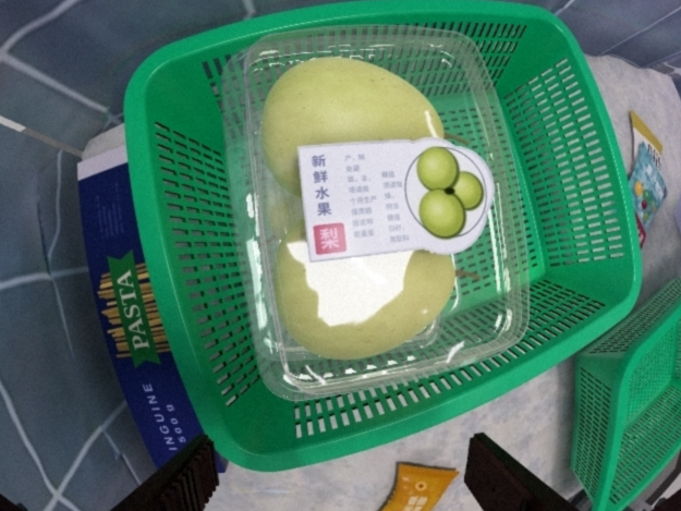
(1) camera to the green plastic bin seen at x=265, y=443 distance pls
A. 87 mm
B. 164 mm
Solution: B
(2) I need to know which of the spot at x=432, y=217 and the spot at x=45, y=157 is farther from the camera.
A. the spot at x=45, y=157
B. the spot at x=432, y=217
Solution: A
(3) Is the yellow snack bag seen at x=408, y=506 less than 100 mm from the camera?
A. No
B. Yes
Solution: A
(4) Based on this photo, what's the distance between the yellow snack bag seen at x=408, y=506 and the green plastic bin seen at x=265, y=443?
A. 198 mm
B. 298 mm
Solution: A
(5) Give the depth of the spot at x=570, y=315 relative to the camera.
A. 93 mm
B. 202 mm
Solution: B
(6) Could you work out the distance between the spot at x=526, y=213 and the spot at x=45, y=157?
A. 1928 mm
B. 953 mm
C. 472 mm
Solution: C
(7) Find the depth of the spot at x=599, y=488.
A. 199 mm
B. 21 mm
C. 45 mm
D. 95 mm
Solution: A
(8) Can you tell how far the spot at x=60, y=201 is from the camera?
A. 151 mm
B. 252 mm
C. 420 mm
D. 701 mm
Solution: B
